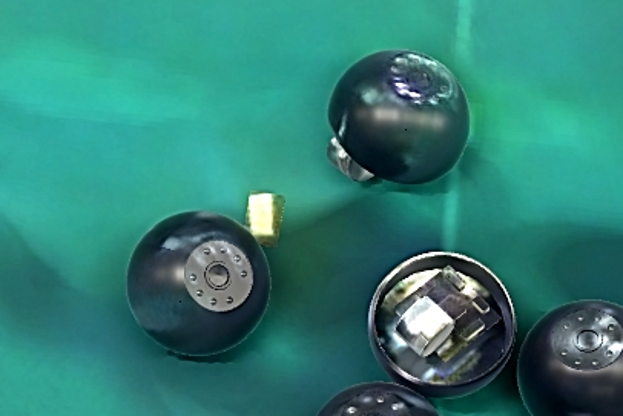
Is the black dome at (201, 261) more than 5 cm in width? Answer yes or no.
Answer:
yes
